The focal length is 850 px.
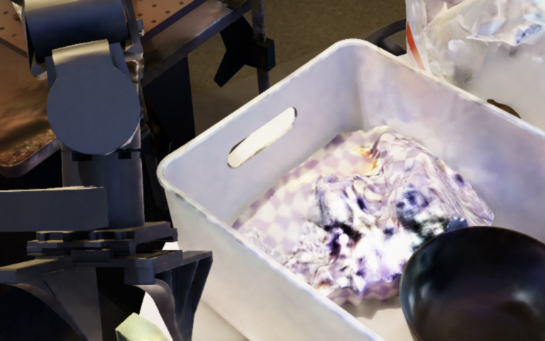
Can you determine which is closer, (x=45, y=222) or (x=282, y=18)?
(x=45, y=222)

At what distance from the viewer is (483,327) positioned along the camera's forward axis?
834 mm

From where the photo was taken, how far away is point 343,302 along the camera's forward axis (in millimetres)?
862

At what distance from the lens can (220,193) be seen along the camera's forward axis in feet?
2.903

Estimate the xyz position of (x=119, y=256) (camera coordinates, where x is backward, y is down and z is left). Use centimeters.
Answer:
(-57.5, 5.8, 10.3)

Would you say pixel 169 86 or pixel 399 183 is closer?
pixel 399 183

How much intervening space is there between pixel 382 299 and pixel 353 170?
15.1cm

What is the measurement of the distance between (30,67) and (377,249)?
15.71 inches

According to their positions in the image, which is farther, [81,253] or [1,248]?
[1,248]

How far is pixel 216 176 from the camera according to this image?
86.6 cm

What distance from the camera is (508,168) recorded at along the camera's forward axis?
2.819 feet

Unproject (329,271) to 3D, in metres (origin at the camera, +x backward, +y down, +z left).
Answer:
(-0.834, 0.099, -0.056)

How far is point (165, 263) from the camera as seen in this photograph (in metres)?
0.570

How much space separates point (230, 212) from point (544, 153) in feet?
1.070

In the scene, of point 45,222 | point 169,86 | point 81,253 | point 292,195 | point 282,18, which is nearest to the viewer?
point 45,222

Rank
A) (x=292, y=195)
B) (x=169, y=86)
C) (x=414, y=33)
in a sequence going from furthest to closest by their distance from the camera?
(x=169, y=86) > (x=414, y=33) > (x=292, y=195)

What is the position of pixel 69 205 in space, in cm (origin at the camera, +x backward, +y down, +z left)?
(-51.5, 2.1, 12.3)

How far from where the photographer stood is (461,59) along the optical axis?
3.113 ft

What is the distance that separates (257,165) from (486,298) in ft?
0.897

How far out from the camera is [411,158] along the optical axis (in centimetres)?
87.4

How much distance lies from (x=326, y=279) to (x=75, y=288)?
0.889 feet

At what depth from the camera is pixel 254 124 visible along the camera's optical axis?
873 millimetres

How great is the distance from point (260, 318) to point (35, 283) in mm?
253
